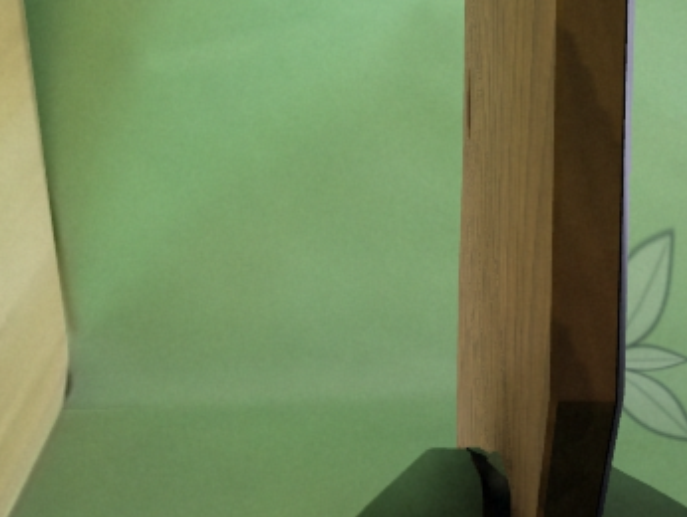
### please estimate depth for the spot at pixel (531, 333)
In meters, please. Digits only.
0.063

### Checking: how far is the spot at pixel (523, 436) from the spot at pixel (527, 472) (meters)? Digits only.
0.003

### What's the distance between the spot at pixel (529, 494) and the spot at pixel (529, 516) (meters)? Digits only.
0.001

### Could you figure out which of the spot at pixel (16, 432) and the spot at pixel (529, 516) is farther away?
spot at pixel (16, 432)

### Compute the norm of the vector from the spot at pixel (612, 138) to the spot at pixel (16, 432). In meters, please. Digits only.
0.697

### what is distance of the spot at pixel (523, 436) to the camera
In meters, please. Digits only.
0.069

